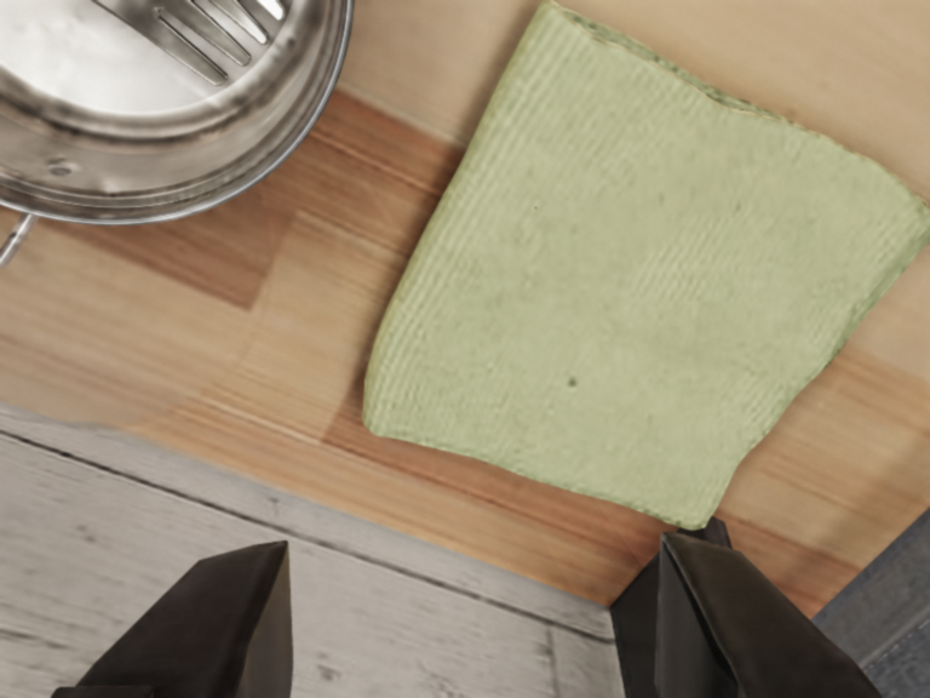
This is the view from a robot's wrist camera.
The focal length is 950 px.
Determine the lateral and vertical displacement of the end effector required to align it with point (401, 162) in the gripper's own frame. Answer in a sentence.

Aligning the claw with point (401, 162) in gripper coordinates takes 2 cm left and 5 cm up.

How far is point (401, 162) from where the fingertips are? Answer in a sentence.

The distance separating point (401, 162) from the fingertips is 11 cm.

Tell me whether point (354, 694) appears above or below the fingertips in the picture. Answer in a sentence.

Point (354, 694) appears below the fingertips in the picture.

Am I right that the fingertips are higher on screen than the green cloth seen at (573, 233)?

No.

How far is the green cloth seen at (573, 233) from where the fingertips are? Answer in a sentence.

The distance separating the green cloth from the fingertips is 10 cm.

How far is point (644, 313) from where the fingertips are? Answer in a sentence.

The distance separating point (644, 313) from the fingertips is 10 cm.

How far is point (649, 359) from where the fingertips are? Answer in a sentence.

The distance separating point (649, 359) from the fingertips is 11 cm.

